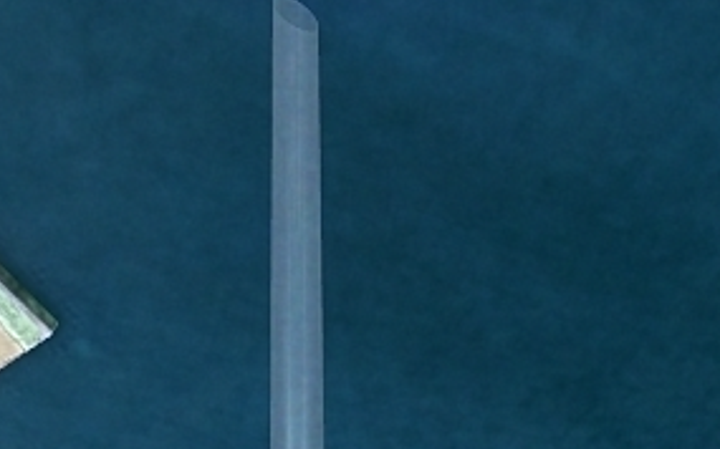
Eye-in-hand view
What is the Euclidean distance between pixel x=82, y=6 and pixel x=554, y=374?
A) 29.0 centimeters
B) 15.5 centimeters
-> A) 29.0 centimeters
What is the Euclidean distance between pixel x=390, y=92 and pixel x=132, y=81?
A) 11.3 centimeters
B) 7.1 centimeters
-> A) 11.3 centimeters
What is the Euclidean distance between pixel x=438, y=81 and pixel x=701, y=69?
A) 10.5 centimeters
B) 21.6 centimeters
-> A) 10.5 centimeters
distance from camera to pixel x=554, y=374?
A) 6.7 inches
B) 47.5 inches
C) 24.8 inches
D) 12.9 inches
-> D) 12.9 inches
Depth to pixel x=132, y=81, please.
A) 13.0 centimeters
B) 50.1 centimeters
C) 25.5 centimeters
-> C) 25.5 centimeters
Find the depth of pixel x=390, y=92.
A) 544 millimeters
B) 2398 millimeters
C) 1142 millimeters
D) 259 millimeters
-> D) 259 millimeters
